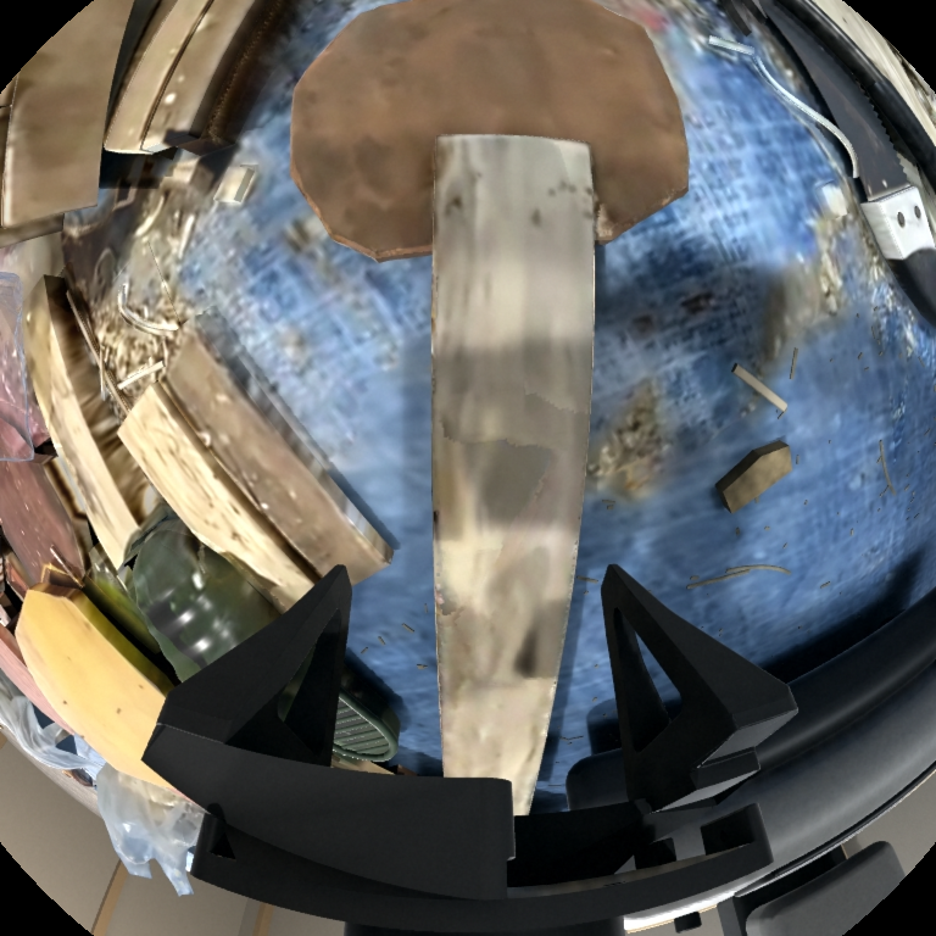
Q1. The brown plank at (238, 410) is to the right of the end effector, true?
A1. No.

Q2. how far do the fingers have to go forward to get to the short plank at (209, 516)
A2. That'd be 0.073 meters.

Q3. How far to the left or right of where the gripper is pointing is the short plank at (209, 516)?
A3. It comes to 0.162 meters to the left.

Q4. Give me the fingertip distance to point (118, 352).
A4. Around 0.258 meters, I'd say.

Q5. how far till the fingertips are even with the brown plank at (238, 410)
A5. Approximately 0.092 meters.

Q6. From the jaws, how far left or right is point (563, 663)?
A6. 0.070 meters to the right, roughly.

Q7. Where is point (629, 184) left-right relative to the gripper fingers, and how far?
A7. Something like 0.068 meters to the right.

